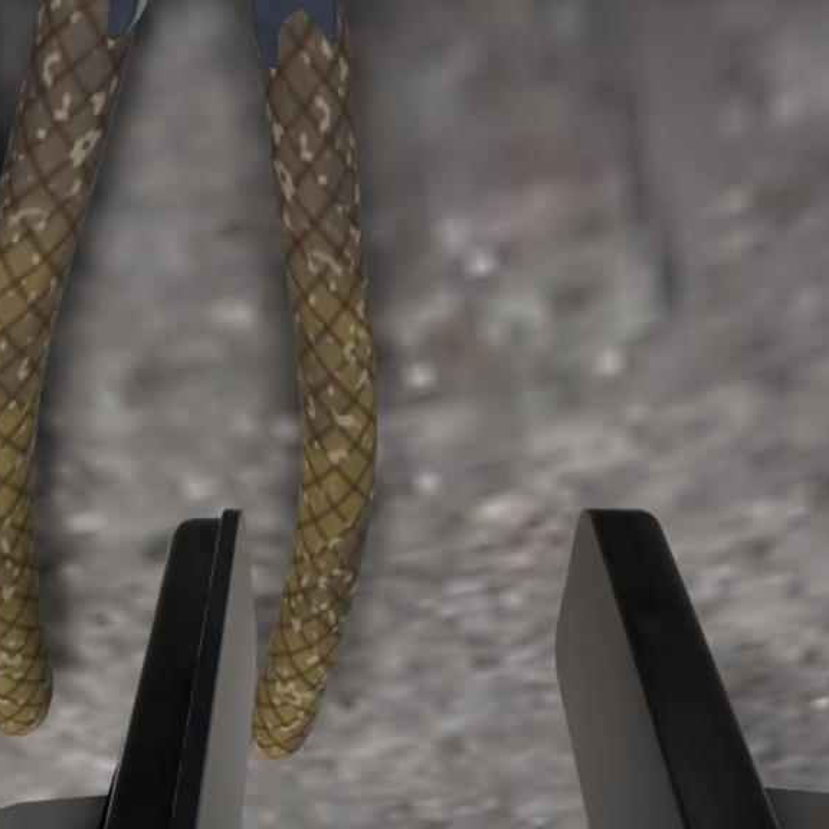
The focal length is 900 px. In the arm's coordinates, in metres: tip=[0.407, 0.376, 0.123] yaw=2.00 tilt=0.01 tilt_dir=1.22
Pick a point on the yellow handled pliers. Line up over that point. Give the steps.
Yellow handled pliers: at (2, 444)
Where the gripper would land: (390, 365)
Offset right in the picture ≈ -0.048 m
Offset up in the picture ≈ -0.003 m
Picture right, in the arm's axes = (cos(yaw), sin(yaw)) = (cos(2.00), sin(2.00)) = (-0.416, 0.909)
Picture up, in the arm's axes = (-sin(yaw), cos(yaw)) = (-0.909, -0.416)
Move = offset right · picture right + offset up · picture up = -0.048 · (-0.416, 0.909) + (-0.003) · (-0.909, -0.416) = (0.023, -0.042) m
New position = tip + move = (0.407, 0.376) + (0.023, -0.042) = (0.430, 0.334) m
Length of the move = √(0.023² + (-0.042)²) = 0.048 m
Lined up before the move (within 0.02 m)? 0.048 ≥ 0.02, so no
